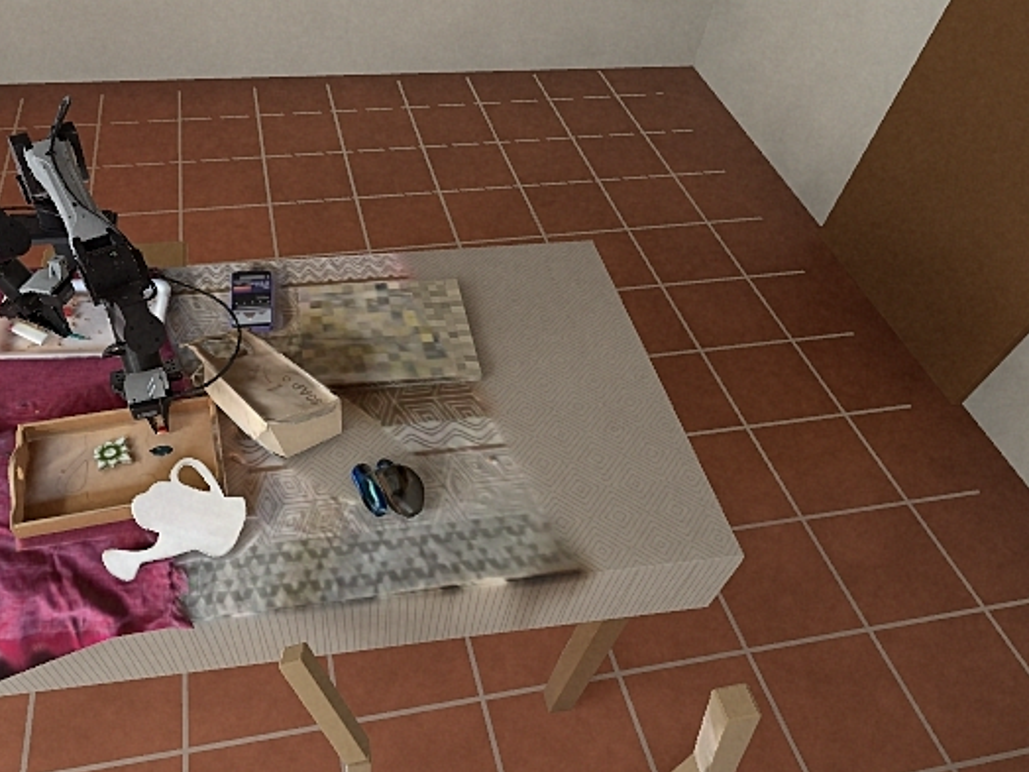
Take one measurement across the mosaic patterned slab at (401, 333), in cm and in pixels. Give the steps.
Actual size: about 29.5 cm
Opposite edges: (302, 340), (468, 330)
Size in the image = sqrt((468 - 302)^2 + (340 - 330)^2) = 166 px
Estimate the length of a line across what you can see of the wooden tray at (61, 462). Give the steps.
Actual size: about 29.8 cm
Opposite edges: (10, 482), (221, 450)
Size in the image = sqrt((221 - 10)^2 + (482 - 450)^2) = 213 px
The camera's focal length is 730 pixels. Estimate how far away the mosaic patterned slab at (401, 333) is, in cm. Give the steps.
Distance = focal length * actual size / size in the image = 730 * 29.5 / 166 = 129.7 cm
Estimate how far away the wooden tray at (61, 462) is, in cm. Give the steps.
Distance = focal length * actual size / size in the image = 730 * 29.8 / 213 = 102.1 cm
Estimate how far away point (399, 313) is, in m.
1.332
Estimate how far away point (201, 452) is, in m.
1.130
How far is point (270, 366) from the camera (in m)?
1.173
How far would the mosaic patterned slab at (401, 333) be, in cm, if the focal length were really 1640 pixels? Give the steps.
Distance = focal length * actual size / size in the image = 1640 * 29.5 / 166 = 291.4 cm
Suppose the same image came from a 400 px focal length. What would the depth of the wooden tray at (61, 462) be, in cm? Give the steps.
Distance = focal length * actual size / size in the image = 400 * 29.8 / 213 = 56.0 cm
